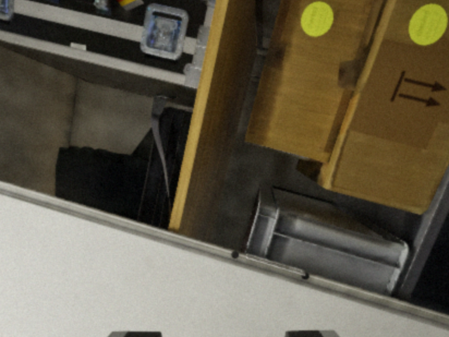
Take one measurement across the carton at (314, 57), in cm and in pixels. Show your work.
Physical span ≈ 19.0 cm
Edge pixels: (269, 46), (360, 70)
Span in the image = √((360 − 269)² + (70 − 46)²) = 94 px
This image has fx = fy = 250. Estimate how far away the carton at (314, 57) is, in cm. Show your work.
Distance from the camera = focal length × physical span ÷ span in the image = 250 × 19.0 ÷ 94 = 50.5 cm
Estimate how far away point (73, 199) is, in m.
1.07
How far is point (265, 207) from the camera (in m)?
0.55
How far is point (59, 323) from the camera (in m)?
0.60
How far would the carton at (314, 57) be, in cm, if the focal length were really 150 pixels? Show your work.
Distance from the camera = focal length × physical span ÷ span in the image = 150 × 19.0 ÷ 94 = 30.3 cm
